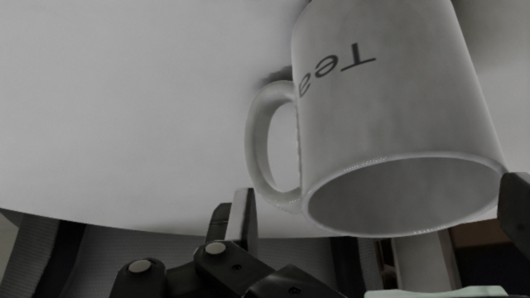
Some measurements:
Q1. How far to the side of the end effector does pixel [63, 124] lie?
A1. Left 179 mm.

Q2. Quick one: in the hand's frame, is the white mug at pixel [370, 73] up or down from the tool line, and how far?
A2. Up 43 mm.

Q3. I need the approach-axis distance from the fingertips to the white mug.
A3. Around 11 mm.

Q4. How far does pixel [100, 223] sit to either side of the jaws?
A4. Left 215 mm.

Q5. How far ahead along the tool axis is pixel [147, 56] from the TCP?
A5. Around 88 mm.

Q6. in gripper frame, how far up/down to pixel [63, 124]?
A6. Down 15 mm.

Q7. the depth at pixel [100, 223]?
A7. Around 452 mm.

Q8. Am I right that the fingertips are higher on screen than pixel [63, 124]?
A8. No.

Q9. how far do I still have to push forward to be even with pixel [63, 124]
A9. Around 126 mm.

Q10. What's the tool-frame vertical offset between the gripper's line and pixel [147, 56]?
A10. Up 37 mm.

